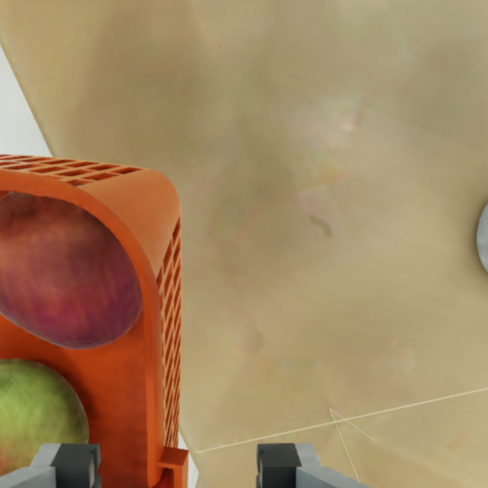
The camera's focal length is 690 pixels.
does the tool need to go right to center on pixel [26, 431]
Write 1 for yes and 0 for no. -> 0
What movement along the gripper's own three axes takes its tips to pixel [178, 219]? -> Expressed in the hand's own frame, the displacement to pixel [178, 219] is 0.4 centimetres to the left, 5.6 centimetres up and 12.1 centimetres forward.
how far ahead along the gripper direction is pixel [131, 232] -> Ignoring sideways offset, pixel [131, 232] is ahead of the fingertips along the gripper's pointing direction by 2.4 centimetres.
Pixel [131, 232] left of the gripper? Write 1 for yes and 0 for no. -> 1
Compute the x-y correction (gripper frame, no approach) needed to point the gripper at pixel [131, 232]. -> Aligning the claw with pixel [131, 232] in gripper coordinates takes 1.4 centimetres to the left and 6.1 centimetres up.
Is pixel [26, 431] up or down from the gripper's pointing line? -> In the tool frame, pointing straight at pixel [26, 431] requires the gripper to move down.
